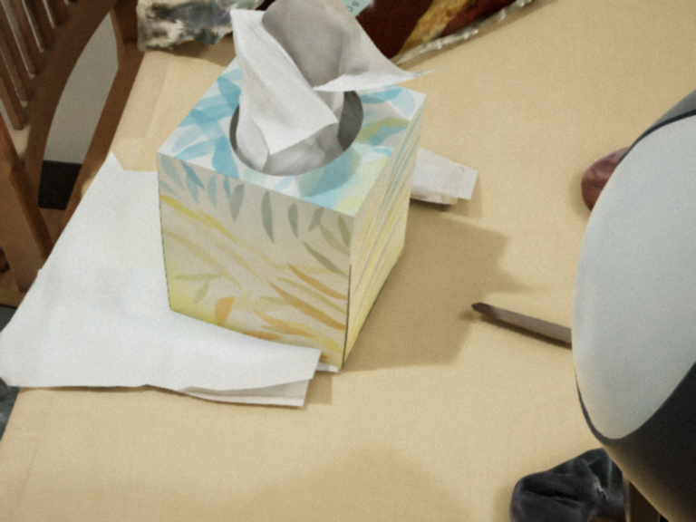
d(the tissue box seen at (342, 191), the white tissue seen at (271, 116)): 5 cm
measured distance the white paper napkin seen at (106, 268) to the spot at (15, 250): 42 cm
the tissue box seen at (342, 191) depth from viewpoint: 57 cm
the white paper napkin seen at (106, 268) distance to camera: 70 cm
camera range to the white tissue seen at (271, 116): 55 cm
the spot at (23, 150) camera range: 109 cm
the spot at (4, 151) camera depth: 100 cm
